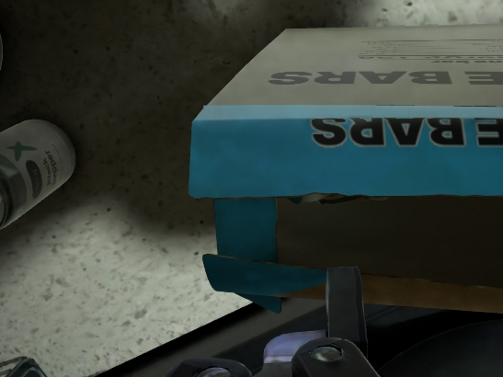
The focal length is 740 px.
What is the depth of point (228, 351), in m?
0.453
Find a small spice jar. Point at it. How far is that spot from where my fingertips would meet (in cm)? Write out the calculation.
Where the fingertips would meet: pixel (456, 297), depth ≈ 17.3 cm
Small spice jar: pixel (28, 150), depth ≈ 41.5 cm
Forward = object depth - fingertip depth = 41.5 - 17.3 = 24.2 cm
Right of the fingertips ≈ -20.3 cm
Down from the fingertips ≈ -5.8 cm
Straight-line distance = sqrt(forward^2 + right^2 + down^2) = sqrt(24.2^2 + (-20.3)^2 + (-5.8)^2) = 32.1 cm
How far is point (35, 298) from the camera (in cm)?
50.6
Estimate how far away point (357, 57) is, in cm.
31.8
